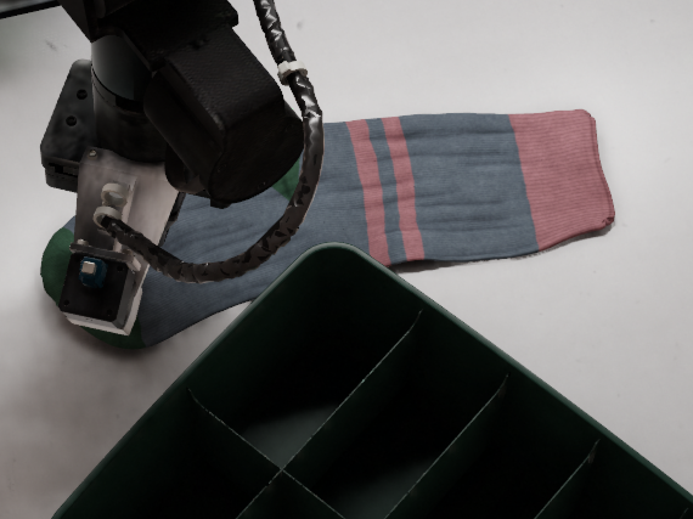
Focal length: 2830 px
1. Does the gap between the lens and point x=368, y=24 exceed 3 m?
no
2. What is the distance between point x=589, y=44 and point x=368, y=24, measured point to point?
0.13 m
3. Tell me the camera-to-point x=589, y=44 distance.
1.64 m
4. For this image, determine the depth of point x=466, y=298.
1.56 m
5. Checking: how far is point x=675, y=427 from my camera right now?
1.53 m
